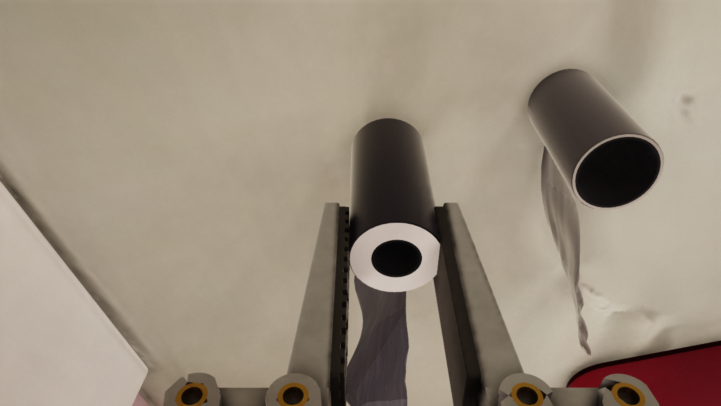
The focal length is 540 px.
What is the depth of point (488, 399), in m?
0.109
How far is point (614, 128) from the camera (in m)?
0.164
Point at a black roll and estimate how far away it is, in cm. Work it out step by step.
Location: (397, 205)
Edge pixels: (349, 261), (438, 263)
Apparent span = √((438 - 349)² + (263 - 261)²) = 89 px
Physical span ≈ 2.6 cm
Depth = focal length · physical span / apparent span = 540 · 2.6 / 89 = 15.8 cm
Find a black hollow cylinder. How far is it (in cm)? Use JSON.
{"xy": [608, 142], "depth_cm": 16.2}
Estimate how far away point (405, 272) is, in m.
0.161
